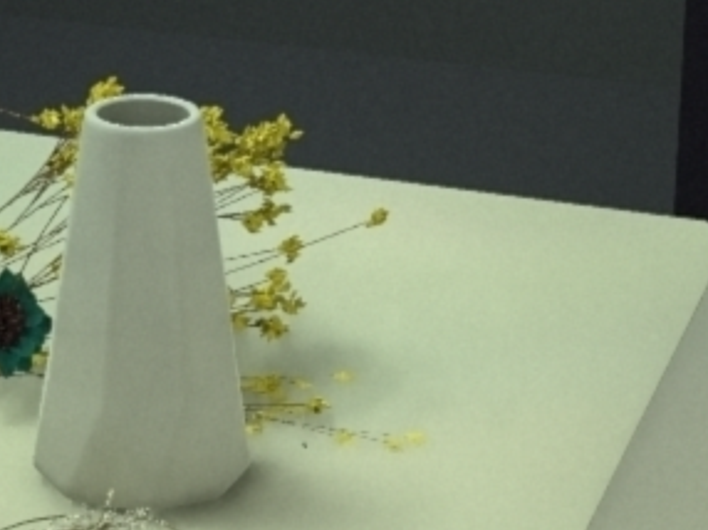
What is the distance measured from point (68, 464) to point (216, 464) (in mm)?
52

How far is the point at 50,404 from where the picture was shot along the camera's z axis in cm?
140.5

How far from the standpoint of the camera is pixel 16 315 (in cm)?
148.4

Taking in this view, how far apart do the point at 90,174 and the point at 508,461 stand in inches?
7.60

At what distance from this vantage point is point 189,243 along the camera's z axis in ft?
4.533

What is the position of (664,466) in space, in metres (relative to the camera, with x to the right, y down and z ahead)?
(0.113, 0.074, 1.451)

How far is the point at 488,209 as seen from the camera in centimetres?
170.5

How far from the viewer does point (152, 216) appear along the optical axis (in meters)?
1.374

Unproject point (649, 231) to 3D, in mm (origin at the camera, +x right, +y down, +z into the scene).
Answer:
(125, -14, 1684)

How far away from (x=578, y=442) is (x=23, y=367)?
0.209 meters

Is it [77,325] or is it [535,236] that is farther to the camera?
[535,236]

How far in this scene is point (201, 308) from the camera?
54.71 inches

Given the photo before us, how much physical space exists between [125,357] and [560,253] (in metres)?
0.320

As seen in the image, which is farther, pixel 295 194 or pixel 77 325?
pixel 295 194

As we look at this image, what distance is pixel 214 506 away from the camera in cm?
140.5

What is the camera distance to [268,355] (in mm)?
1541
